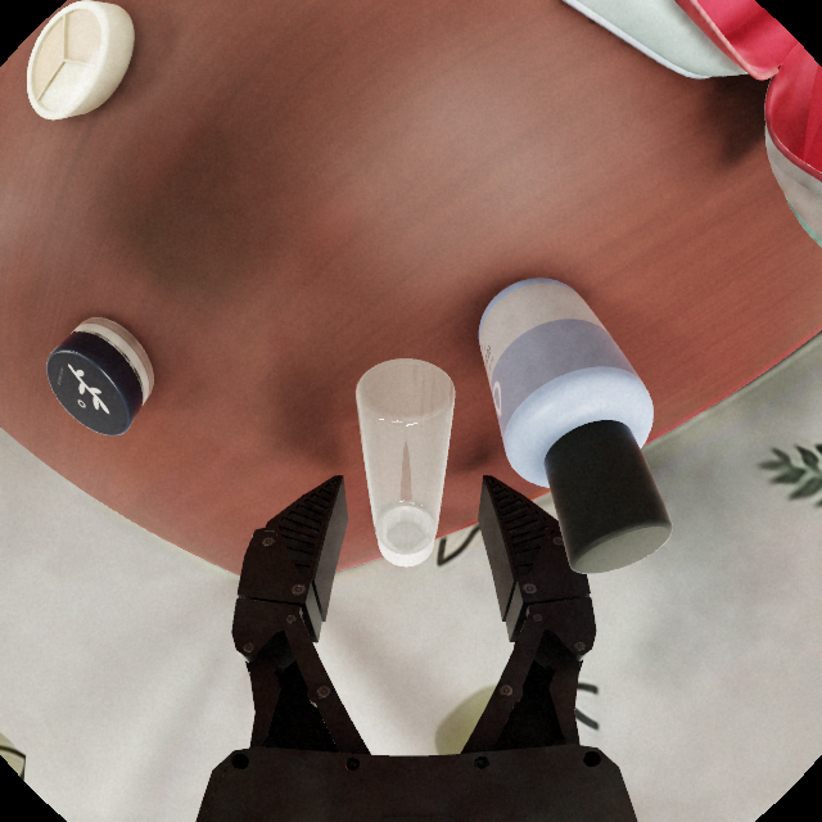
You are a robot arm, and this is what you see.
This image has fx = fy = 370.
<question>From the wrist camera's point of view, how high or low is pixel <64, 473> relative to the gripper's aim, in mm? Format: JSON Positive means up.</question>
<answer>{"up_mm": -31}</answer>
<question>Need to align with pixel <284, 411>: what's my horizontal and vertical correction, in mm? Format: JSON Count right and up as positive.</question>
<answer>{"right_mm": -62, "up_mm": 41}</answer>
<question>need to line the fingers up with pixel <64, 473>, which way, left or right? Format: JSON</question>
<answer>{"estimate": "left"}</answer>
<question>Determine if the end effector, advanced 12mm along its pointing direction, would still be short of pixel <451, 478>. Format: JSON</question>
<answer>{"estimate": true}</answer>
